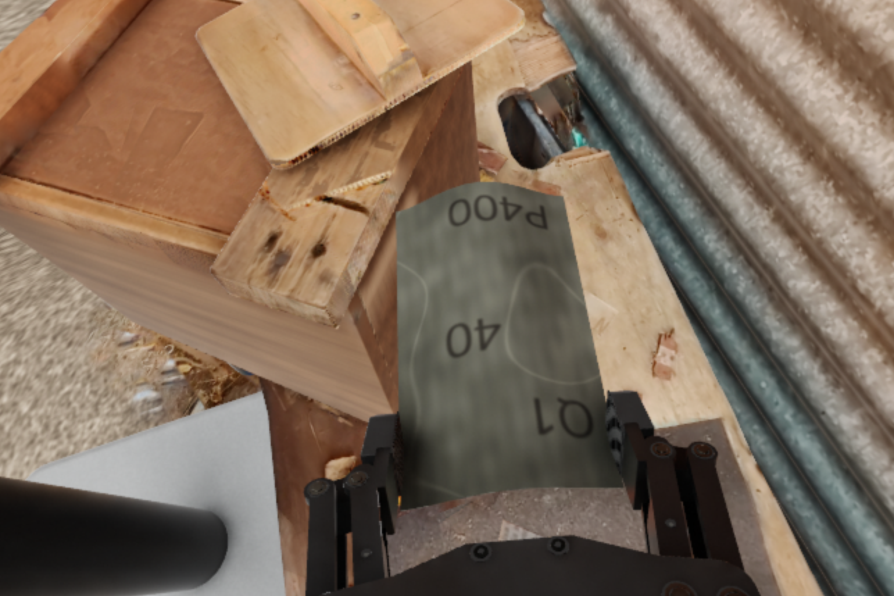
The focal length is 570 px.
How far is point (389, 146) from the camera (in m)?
0.280
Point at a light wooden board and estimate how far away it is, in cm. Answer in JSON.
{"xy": [381, 49], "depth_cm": 26.2}
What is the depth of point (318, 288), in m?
0.246
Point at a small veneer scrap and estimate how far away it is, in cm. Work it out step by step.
Position in the image: (665, 357)
Edge pixels: (663, 333), (663, 377)
Apparent size = 377 - 333 = 44 px
Physical size ≈ 3.9 cm
Depth = focal length · physical size / apparent size = 570 · 3.9 / 44 = 50.5 cm
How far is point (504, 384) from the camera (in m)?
0.173
